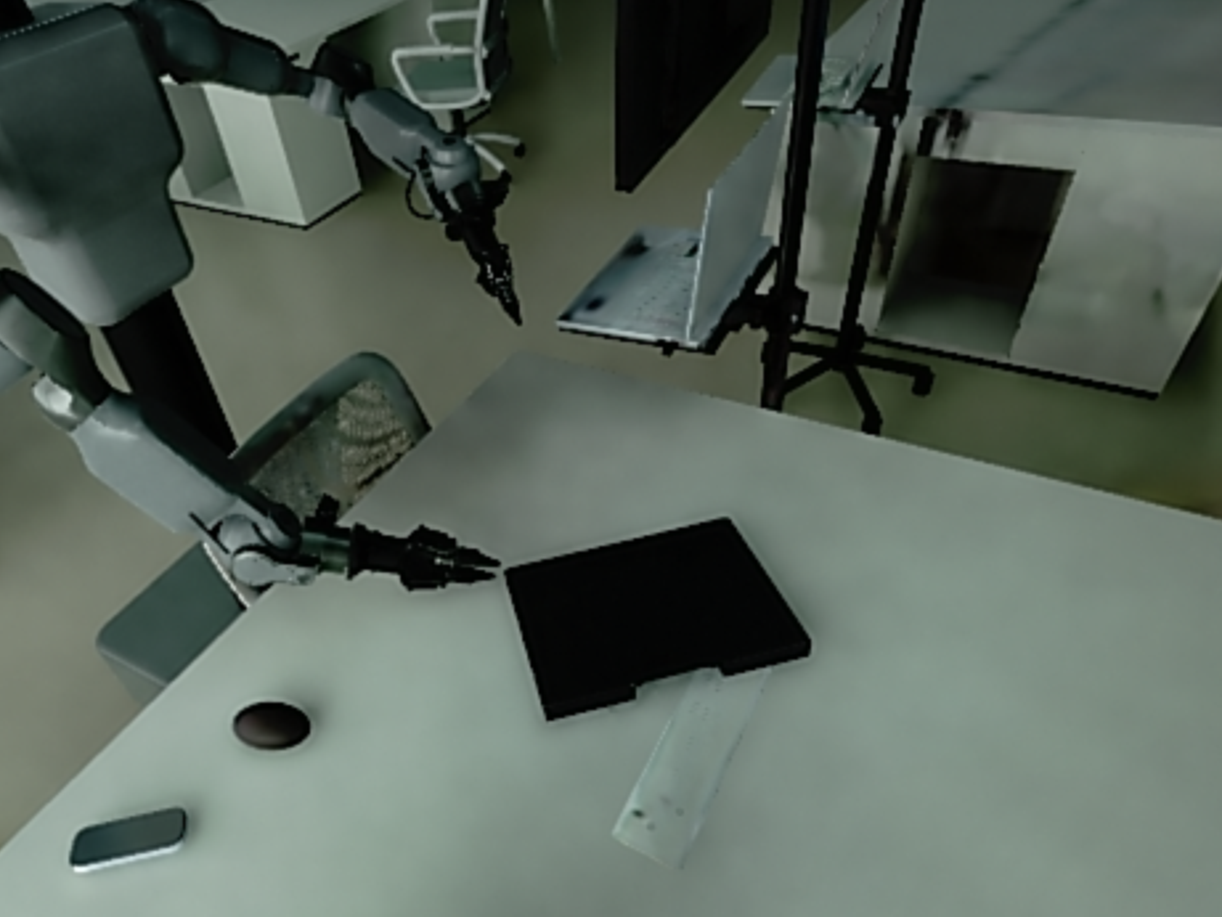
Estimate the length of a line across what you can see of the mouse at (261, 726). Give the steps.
Real size ≈ 9.7 cm
Edges: (230, 726), (312, 726)
Apparent size = 312 − 230 = 82 px
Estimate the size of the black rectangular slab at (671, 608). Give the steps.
Real size ≈ 32.4 cm
Edges: (525, 645), (773, 583)
Apparent size = √((773 − 525)² + (645 − 583)²) = 256 px
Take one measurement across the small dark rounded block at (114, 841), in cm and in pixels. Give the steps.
Real size ≈ 12.7 cm
Edges: (69, 852), (187, 826)
Apparent size = √((187 − 69)² + (852 − 826)²) = 121 px
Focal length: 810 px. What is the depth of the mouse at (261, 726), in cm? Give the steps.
Distance from the camera = focal length × real size / apparent size = 810 × 9.7 / 82 = 95.8 cm
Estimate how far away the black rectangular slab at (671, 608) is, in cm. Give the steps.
Distance from the camera = focal length × real size / apparent size = 810 × 32.4 / 256 = 102.5 cm
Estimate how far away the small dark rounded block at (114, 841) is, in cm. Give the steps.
Distance from the camera = focal length × real size / apparent size = 810 × 12.7 / 121 = 85.0 cm
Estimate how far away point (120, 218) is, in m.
1.166
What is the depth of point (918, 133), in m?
2.179
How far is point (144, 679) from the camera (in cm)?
167.1
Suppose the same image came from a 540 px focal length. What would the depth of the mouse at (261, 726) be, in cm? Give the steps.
Distance from the camera = focal length × real size / apparent size = 540 × 9.7 / 82 = 63.9 cm
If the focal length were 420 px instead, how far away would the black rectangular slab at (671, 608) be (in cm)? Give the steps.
Distance from the camera = focal length × real size / apparent size = 420 × 32.4 / 256 = 53.2 cm
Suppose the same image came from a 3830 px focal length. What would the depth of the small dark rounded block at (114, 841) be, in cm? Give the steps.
Distance from the camera = focal length × real size / apparent size = 3830 × 12.7 / 121 = 402.0 cm
